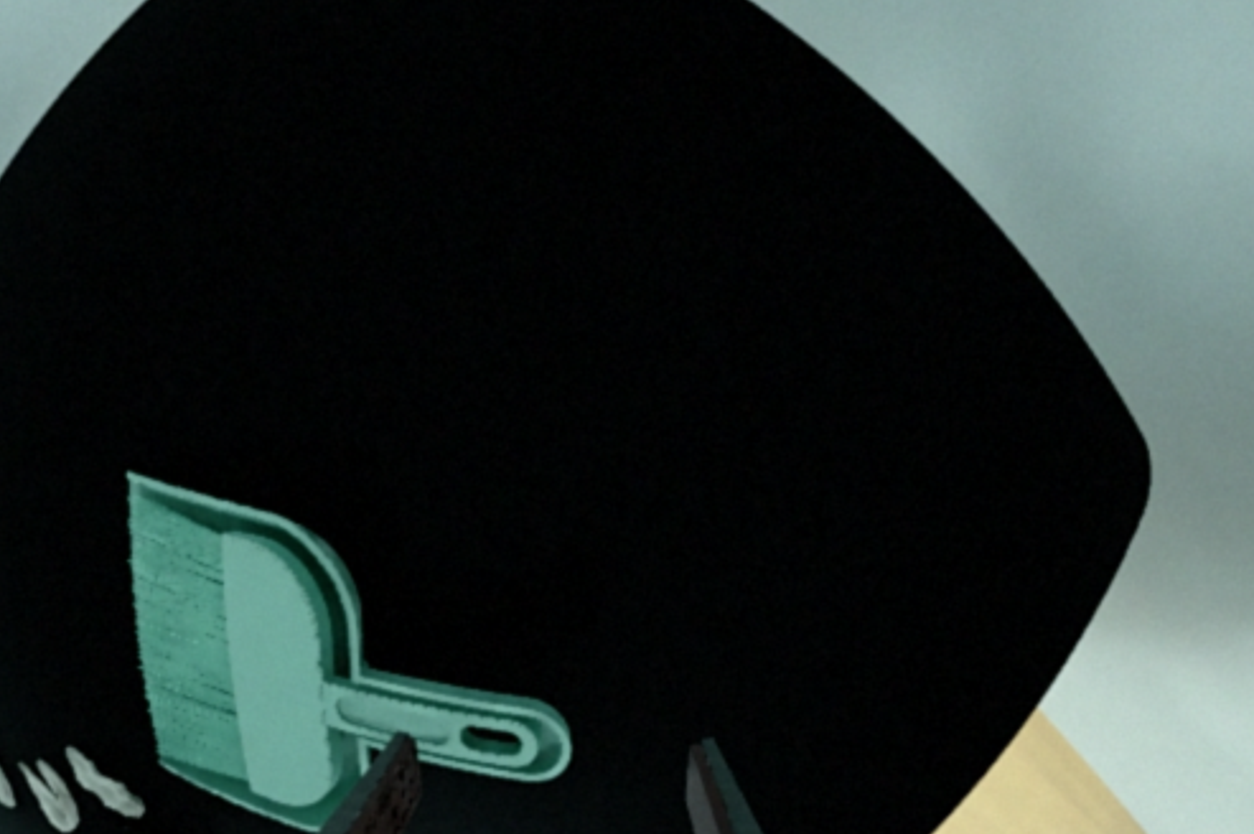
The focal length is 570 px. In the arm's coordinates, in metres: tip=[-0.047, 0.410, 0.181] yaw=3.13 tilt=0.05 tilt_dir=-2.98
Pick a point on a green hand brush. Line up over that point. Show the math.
Green hand brush: at (286, 746)
Going straight down, the gripper lands at: (555, 660)
Offset right in the image: about -0.111 m
Offset up in the image: about -0.039 m
Image right, in the arm's axes = (cos(yaw), sin(yaw)) = (cos(3.13), sin(3.13)) = (-1.000, 0.012)
Image up, in the arm's axes = (-sin(yaw), cos(yaw)) = (-0.012, -1.000)
Move = offset right * image right + offset up * image up = -0.111 * (-1.000, 0.012) + (-0.039) * (-0.012, -1.000) = (0.111, 0.038) m
Goal = tip + move = (-0.047, 0.410) + (0.111, 0.038) = (0.064, 0.448) m
Length of the move = sqrt(0.111^2 + 0.038^2) = 0.117 m
Lined up before the move (within 0.02 m)? 0.117 >= 0.02, so no
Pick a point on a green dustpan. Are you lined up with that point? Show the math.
Green dustpan: at (220, 512)
Going straight down, the gripper lands at: (555, 660)
Offset right in the image: about -0.147 m
Offset up in the image: about 0.054 m
Image right, in the arm's axes = (cos(yaw), sin(yaw)) = (cos(3.13), sin(3.13)) = (-1.000, 0.012)
Image up, in the arm's axes = (-sin(yaw), cos(yaw)) = (-0.012, -1.000)
Move = offset right * image right + offset up * image up = -0.147 * (-1.000, 0.012) + 0.054 * (-0.012, -1.000) = (0.146, -0.056) m
Goal = tip + move = (-0.047, 0.410) + (0.146, -0.056) = (0.099, 0.354) m
Length of the move = sqrt(0.146^2 + (-0.056)^2) = 0.156 m
Lined up (within 0.02 m)? 0.156 >= 0.02, so no
